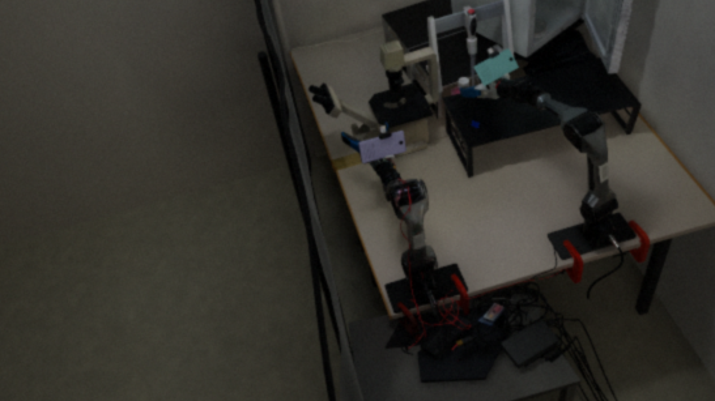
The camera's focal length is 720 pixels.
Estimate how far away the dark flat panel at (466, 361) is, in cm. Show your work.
Physical size ≈ 23.9 cm
Edge pixels: (419, 373), (499, 353)
Size in pixels = √((499 − 419)² + (373 − 353)²) = 82 px
Depth = focal length × physical size ÷ size in pixels = 720 × 23.9 ÷ 82 = 209.9 cm
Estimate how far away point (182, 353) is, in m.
3.013
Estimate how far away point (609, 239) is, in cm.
214.5
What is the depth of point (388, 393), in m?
2.070
